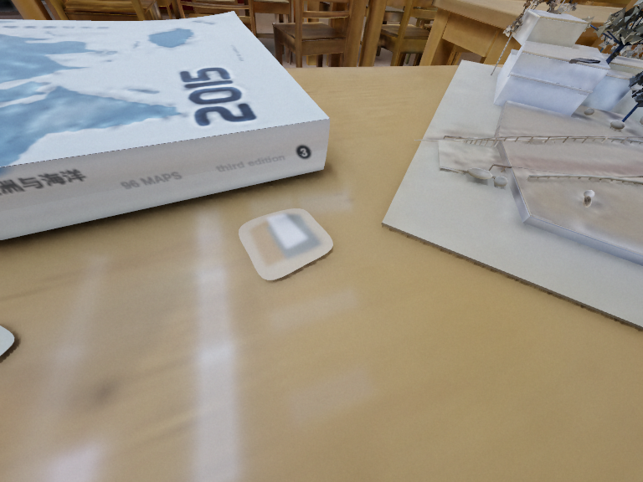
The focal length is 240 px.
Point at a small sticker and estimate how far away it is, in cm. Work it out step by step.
Pixel: (293, 228)
Edges: (249, 257), (317, 222)
Apparent size = √((317 − 249)² + (257 − 222)²) = 76 px
Real size ≈ 3.5 cm
Depth = focal length × real size / apparent size = 240 × 3.5 / 76 = 11.1 cm
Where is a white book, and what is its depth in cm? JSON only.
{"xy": [214, 134], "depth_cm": 10.2}
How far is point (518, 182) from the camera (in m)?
0.132
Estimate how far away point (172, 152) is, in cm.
9.7
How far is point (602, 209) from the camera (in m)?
0.122
